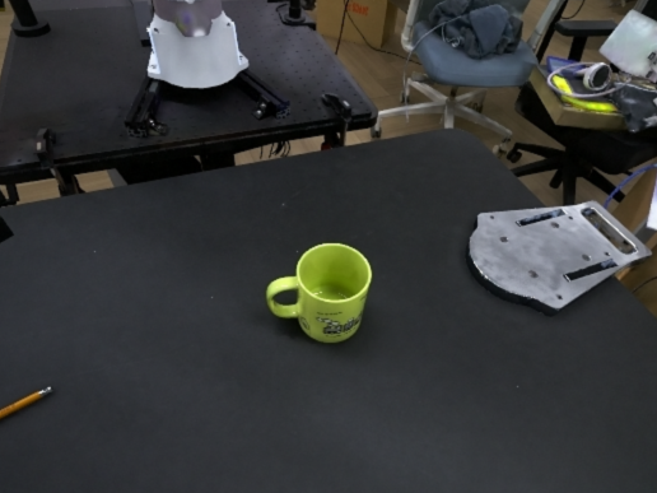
the shallow cardboard box @ <643, 47> z-depth: 1403 mm
more distant: the crumpled clothing @ <473, 22> or the silver metal plate @ <546, 245>: the crumpled clothing
the crumpled clothing @ <473, 22> to the silver metal plate @ <546, 245> straight line: 1370 mm
proximity winner the surface at <383, 271> vs the orange hex key @ <37, 396>: the orange hex key @ <37, 396>
viewer distance to the yellow green cup @ <336, 292>: 558 mm
